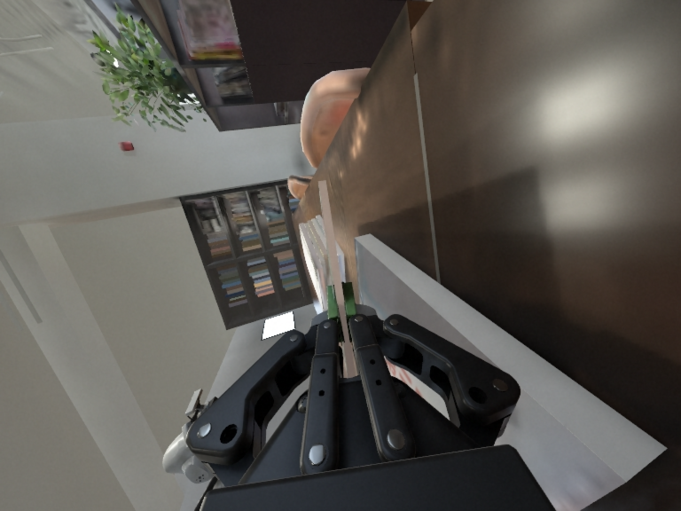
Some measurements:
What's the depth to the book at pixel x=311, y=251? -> approx. 585 mm
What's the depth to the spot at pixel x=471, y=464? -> approx. 30 mm
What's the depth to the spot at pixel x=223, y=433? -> approx. 76 mm
